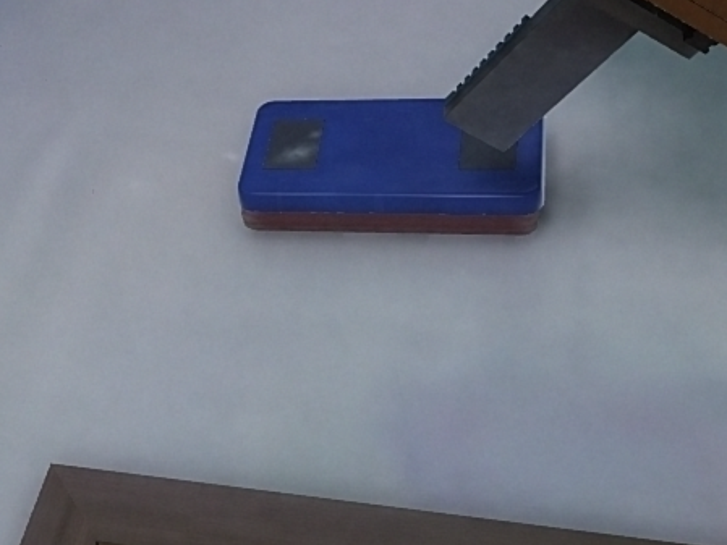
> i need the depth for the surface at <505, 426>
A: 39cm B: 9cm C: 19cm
A
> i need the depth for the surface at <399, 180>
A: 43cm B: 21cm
A
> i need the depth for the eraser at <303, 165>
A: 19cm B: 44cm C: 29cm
B
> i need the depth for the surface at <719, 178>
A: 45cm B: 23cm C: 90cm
A
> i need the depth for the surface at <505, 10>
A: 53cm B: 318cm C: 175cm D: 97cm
A
